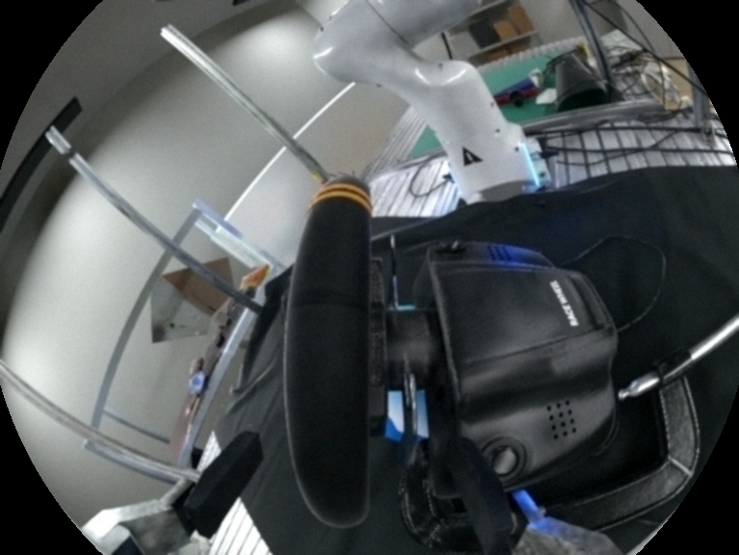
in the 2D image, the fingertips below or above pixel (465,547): Above.
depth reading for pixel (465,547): 14.3 cm.
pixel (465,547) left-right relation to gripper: Right.
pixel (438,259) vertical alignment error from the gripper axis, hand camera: 10.3 cm up.
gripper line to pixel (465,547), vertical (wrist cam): 17.2 cm down.
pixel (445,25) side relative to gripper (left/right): Right.
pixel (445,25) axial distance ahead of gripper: 9.0 cm.
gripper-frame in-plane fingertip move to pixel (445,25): 9.7 cm right and 38.4 cm up.
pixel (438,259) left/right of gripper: Right.
